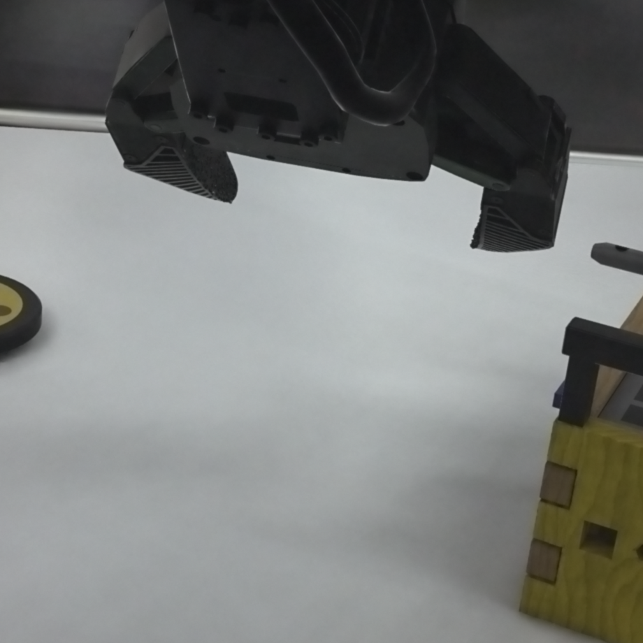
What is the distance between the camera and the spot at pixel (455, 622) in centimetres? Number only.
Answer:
55.6
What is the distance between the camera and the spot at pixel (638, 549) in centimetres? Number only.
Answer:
53.8
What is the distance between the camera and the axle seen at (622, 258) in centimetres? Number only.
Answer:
67.0
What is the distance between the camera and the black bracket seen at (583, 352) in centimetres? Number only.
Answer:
51.6
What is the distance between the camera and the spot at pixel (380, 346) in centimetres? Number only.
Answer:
75.3
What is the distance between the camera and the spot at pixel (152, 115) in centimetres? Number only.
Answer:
51.4
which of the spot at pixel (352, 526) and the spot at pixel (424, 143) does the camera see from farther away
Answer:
spot at pixel (352, 526)
